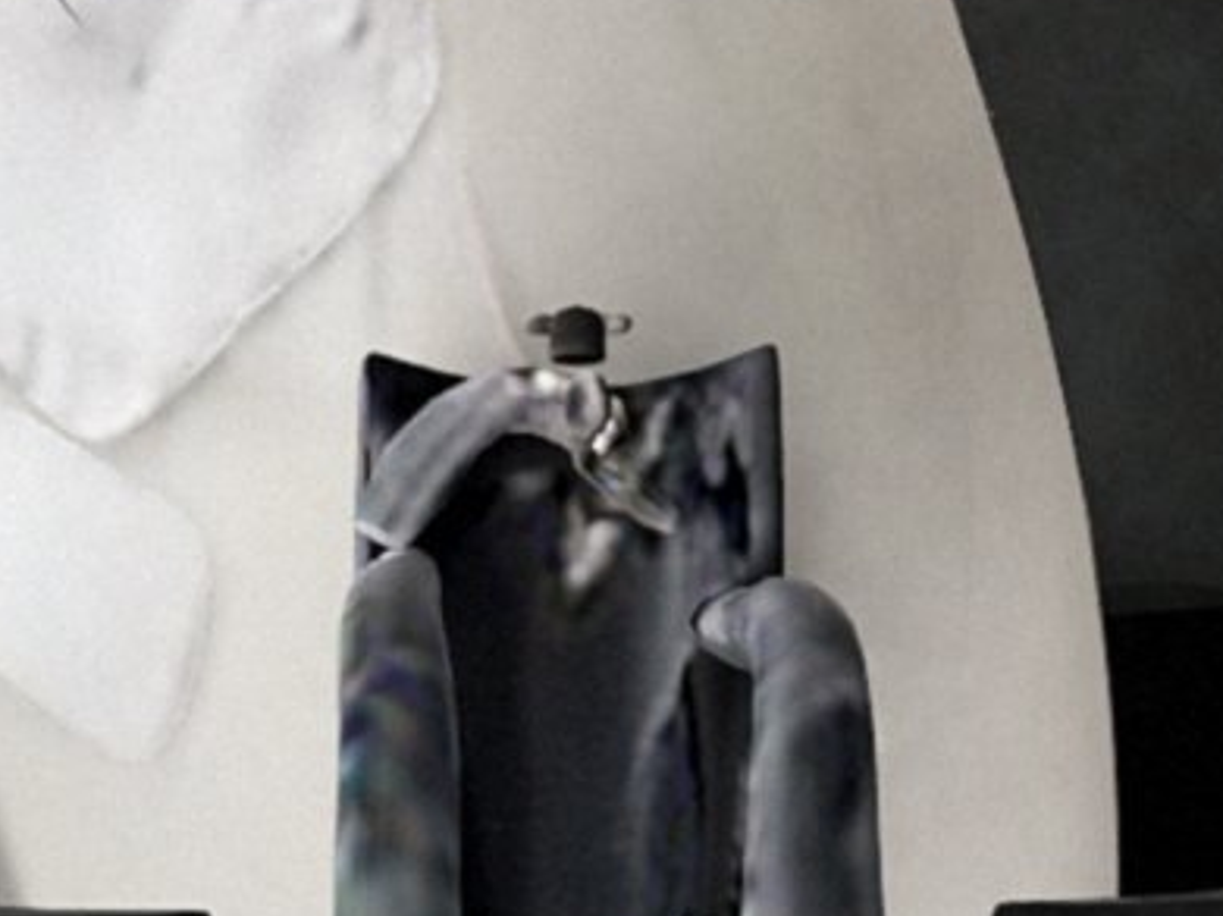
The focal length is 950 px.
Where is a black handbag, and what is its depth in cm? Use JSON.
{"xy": [619, 785], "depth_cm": 20.3}
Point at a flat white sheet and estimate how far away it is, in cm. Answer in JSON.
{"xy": [164, 114], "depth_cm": 30.9}
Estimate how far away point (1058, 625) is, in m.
0.330
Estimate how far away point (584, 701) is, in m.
0.202
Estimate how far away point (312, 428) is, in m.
0.326
